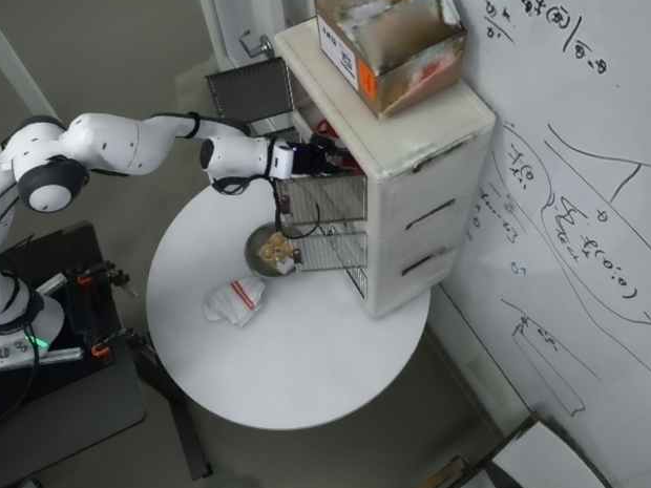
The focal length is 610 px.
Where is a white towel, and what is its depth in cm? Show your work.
Location: (249, 299)
Edges: (208, 319), (261, 292)
Size in the image = sqrt((261 - 208)^2 + (319 - 292)^2) = 59 px
Physical size ≈ 19.2 cm
Depth = focal length * physical size / size in the image = 610 * 19.2 / 59 = 198.5 cm
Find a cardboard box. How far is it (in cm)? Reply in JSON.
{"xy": [387, 15], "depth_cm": 116.4}
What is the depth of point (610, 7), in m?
0.89
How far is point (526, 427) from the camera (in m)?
1.71
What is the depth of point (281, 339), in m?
1.85
